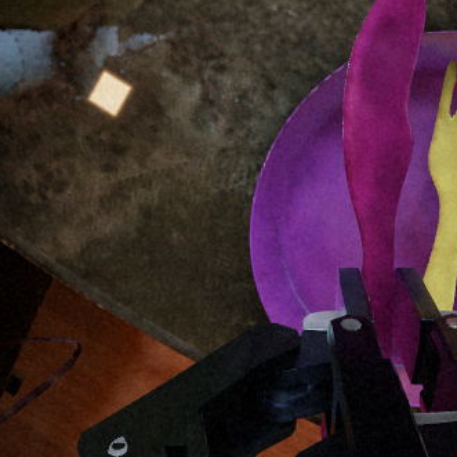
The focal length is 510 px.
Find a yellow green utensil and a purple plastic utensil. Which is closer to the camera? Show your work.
Yellow green utensil: pixel (453, 181), depth ≈ 22.8 cm
Purple plastic utensil: pixel (376, 93), depth ≈ 14.3 cm
Compare the depths: 14.3 < 22.8
Closer: purple plastic utensil
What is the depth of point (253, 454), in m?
0.108
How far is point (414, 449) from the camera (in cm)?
7.2
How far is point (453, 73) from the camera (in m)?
0.219
